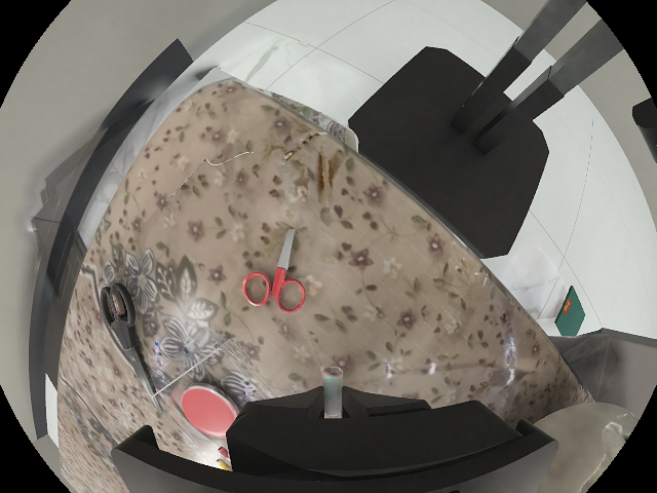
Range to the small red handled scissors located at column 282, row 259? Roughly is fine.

5 in

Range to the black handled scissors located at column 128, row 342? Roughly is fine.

5 in

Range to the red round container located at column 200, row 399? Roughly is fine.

5 in

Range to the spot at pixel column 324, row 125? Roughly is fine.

11 in

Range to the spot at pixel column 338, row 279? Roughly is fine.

6 in

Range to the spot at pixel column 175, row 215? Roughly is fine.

6 in

